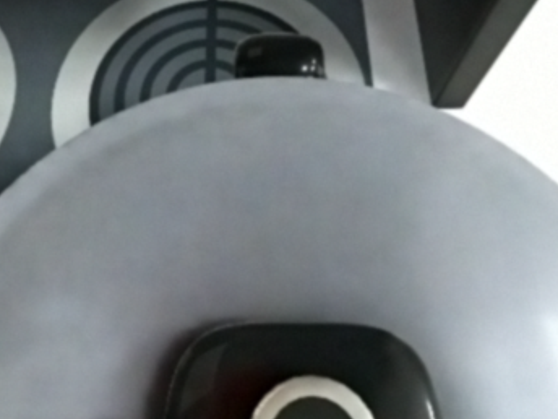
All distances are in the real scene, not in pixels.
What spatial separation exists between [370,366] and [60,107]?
175mm

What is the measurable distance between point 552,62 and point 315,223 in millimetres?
180

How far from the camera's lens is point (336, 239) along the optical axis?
0.324ft

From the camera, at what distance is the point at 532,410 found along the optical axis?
0.09 m

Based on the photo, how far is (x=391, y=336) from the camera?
87mm

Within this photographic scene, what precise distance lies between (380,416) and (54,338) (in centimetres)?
4.8

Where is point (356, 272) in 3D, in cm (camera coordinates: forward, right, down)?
(9.7, 1.2, 0.9)

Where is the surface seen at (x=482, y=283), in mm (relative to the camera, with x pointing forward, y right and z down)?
(99, 31, 11)

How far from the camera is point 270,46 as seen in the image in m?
0.13

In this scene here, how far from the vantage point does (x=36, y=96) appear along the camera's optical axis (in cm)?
22.1

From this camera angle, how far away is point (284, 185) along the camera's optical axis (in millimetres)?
103

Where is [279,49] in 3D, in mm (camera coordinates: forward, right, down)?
(128, 0, -34)

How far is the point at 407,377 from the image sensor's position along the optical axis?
84 mm

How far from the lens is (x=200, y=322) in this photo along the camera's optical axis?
9.2cm

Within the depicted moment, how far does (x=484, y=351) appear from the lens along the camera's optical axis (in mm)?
95
